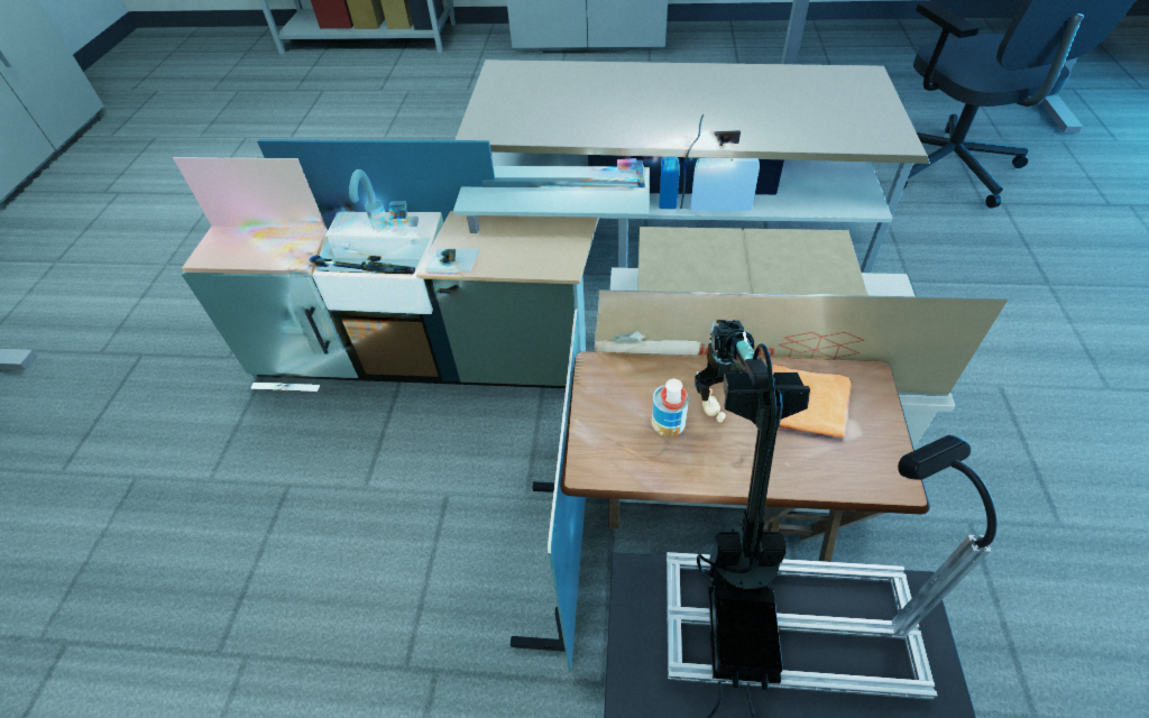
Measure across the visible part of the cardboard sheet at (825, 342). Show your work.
Physical size ≈ 75.7 cm
Opposite edges: (594, 336), (979, 346)
Size in the image = √((979 − 594)² + (346 − 336)²) = 385 px
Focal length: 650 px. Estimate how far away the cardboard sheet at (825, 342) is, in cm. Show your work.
Depth = focal length × physical size ÷ size in the image = 650 × 75.7 ÷ 385 = 127.8 cm
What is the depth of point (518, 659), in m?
1.65
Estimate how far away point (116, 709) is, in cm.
161.8
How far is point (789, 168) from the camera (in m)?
2.37
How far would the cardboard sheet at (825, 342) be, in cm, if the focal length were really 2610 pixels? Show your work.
Depth = focal length × physical size ÷ size in the image = 2610 × 75.7 ÷ 385 = 513.2 cm
